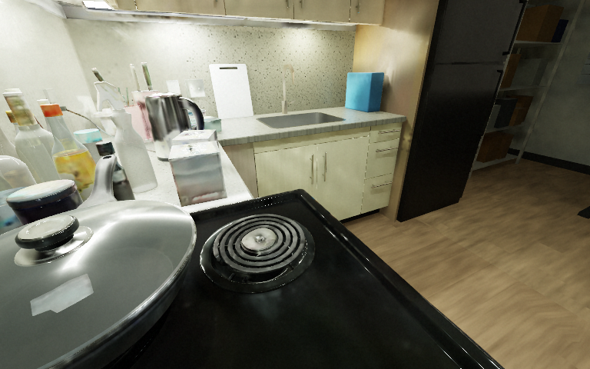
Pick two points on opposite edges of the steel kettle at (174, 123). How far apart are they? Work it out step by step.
Physical size ≈ 19.6 cm
Edges: (150, 129), (203, 117)
Size in pixels = √((203 − 150)² + (129 − 117)²) = 54 px
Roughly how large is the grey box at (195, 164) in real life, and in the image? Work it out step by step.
Physical size ≈ 16.6 cm
Edges: (191, 143), (203, 202)
Size in pixels = √((203 − 191)² + (202 − 143)²) = 60 px
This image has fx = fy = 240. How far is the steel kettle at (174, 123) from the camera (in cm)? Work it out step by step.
Depth = focal length × physical size ÷ size in pixels = 240 × 19.6 ÷ 54 = 87.1 cm
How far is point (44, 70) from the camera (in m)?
0.981
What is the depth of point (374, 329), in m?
0.265
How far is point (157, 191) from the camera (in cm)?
69.2
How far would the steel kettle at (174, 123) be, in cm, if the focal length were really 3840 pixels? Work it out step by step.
Depth = focal length × physical size ÷ size in pixels = 3840 × 19.6 ÷ 54 = 1393.8 cm
